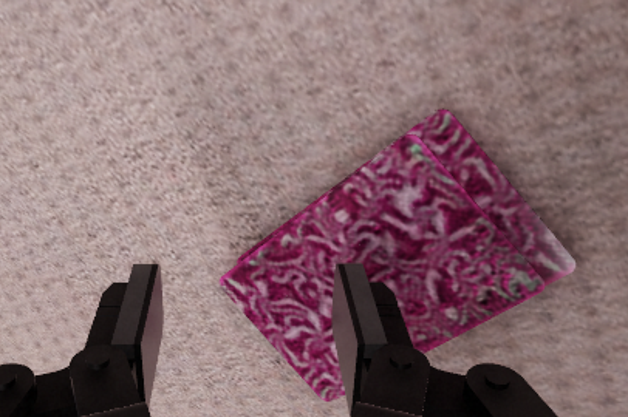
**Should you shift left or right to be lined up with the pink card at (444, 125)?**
right

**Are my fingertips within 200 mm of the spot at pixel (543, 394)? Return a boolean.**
true

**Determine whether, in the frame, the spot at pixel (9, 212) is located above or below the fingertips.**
above

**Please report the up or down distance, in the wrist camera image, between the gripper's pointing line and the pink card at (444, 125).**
42 mm up

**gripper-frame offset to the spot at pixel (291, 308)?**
15 mm right; 26 mm down; 33 mm forward

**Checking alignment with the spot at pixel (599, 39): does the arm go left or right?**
right

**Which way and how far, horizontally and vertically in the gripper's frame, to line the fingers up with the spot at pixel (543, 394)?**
89 mm right; 38 mm down

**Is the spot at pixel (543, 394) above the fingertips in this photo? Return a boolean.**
false

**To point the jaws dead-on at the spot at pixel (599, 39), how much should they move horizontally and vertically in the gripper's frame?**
82 mm right; 67 mm up

